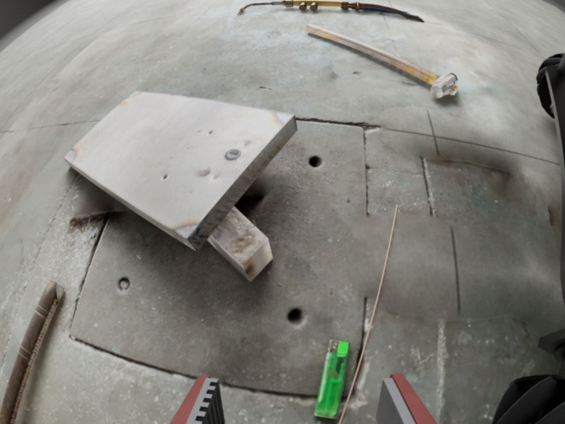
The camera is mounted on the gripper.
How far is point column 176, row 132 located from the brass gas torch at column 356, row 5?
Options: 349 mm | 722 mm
722 mm
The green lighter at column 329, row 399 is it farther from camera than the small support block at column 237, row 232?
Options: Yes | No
No
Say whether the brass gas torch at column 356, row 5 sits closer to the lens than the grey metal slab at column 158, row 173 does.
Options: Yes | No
No
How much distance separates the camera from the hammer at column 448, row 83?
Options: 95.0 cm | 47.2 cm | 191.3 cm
47.2 cm
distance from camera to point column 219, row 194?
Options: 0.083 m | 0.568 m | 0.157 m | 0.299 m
0.299 m
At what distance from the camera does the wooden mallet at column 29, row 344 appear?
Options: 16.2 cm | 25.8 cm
25.8 cm
